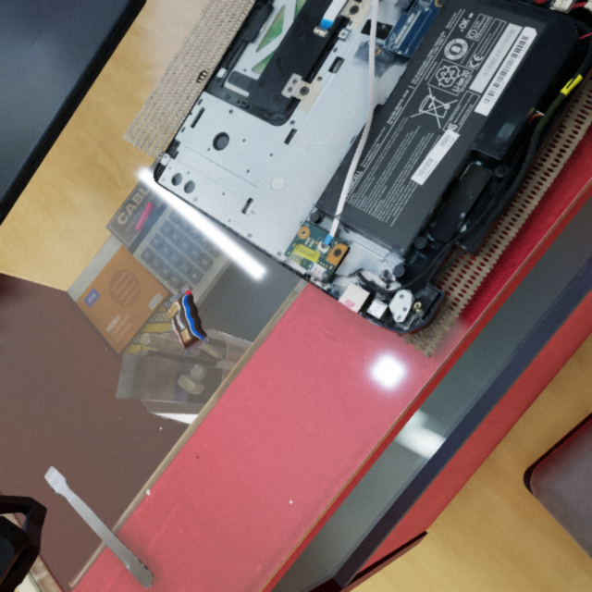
**Question:** Across, is the brown candy wrapper bigger than 40 millimeters?
**Answer:** no

**Question:** Of the brown candy wrapper and the woven mat at (466, 277), which lies nearer to the camera?
**Answer:** Pretty sure it's the woven mat.

